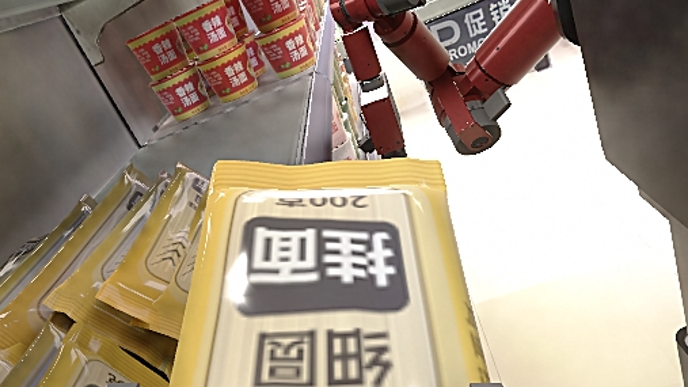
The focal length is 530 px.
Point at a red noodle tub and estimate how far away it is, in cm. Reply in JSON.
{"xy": [166, 61], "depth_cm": 107.4}
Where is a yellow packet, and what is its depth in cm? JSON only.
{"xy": [173, 216], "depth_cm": 38.0}
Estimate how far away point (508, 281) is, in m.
1.888
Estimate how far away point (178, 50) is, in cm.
108.5
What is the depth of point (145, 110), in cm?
114.7
